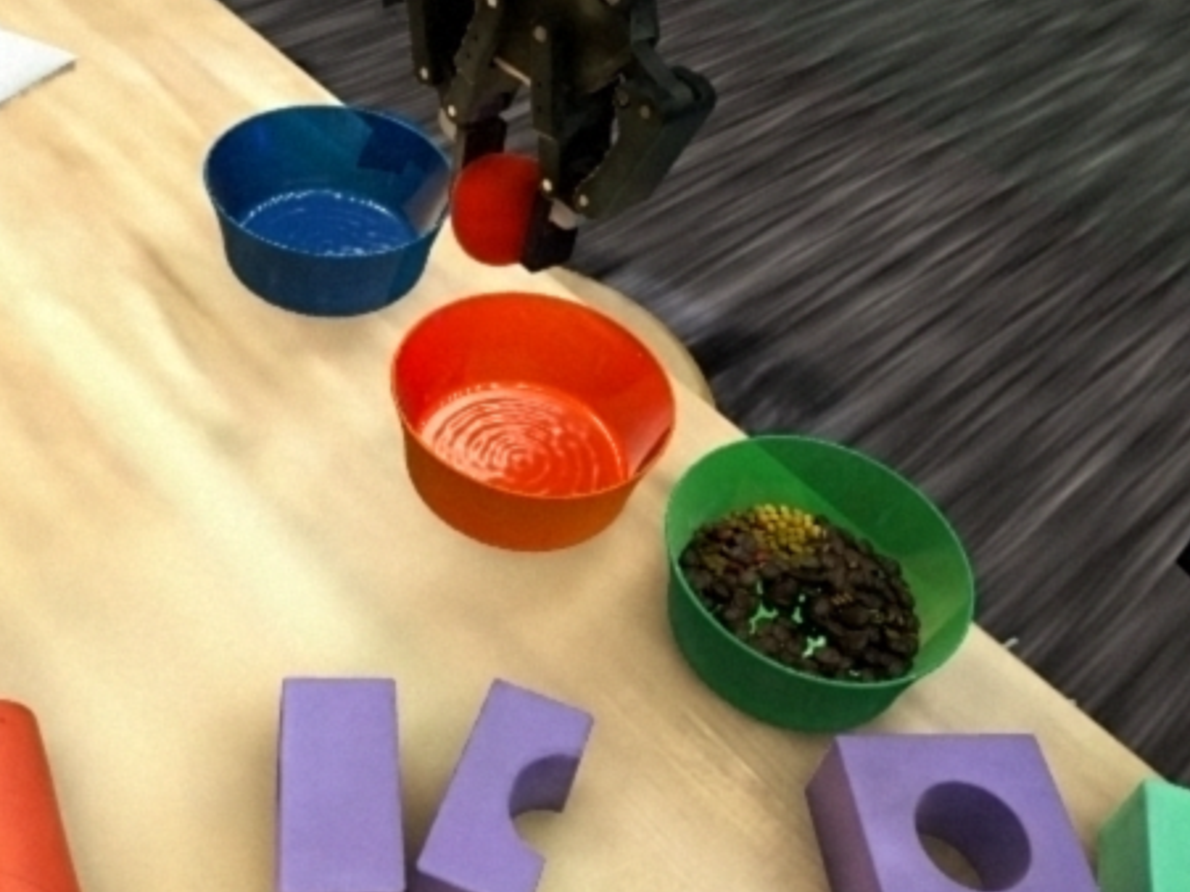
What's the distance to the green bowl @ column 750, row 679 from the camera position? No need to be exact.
0.52 m

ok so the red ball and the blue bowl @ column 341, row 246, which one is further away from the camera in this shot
The blue bowl

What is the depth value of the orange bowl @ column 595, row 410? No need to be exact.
0.65 m

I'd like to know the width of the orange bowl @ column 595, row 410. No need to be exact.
0.12 m

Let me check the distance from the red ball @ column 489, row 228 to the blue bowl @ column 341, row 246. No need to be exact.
0.20 m

